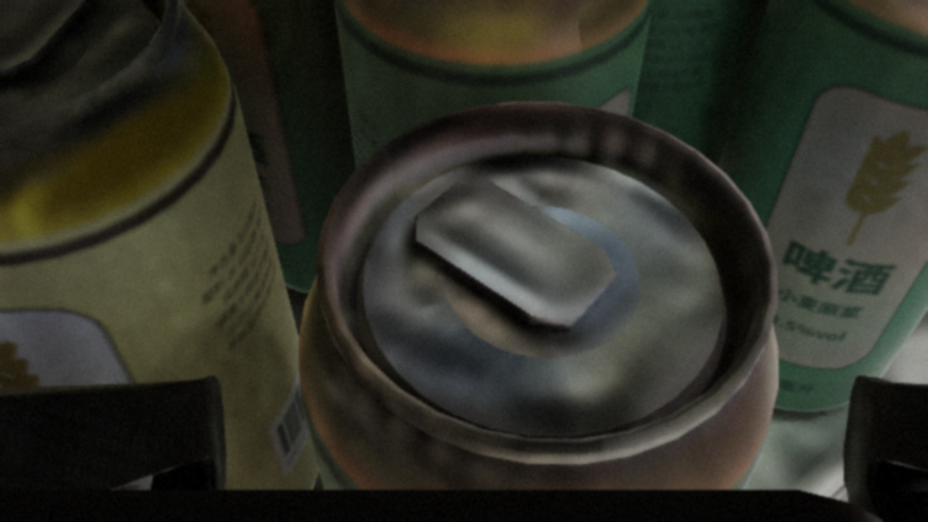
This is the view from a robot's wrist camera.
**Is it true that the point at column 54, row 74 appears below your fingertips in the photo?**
Nope.

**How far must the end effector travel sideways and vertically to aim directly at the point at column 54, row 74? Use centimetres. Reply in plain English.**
Move 7.2 centimetres to the left and 4.1 centimetres up.

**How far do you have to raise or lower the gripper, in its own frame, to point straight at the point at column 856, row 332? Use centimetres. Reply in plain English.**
The up/down move of the end effector in its own frame that lines it up with the point at column 856, row 332 is 2.8 centimetres down.

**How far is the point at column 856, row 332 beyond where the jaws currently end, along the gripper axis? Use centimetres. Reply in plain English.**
Approx. 11.4 centimetres.

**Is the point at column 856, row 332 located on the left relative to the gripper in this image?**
Nope.

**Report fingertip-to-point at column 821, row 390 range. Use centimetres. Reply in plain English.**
I estimate 16.8 centimetres.

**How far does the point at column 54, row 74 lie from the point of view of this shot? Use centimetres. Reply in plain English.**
Approximately 13.6 centimetres.

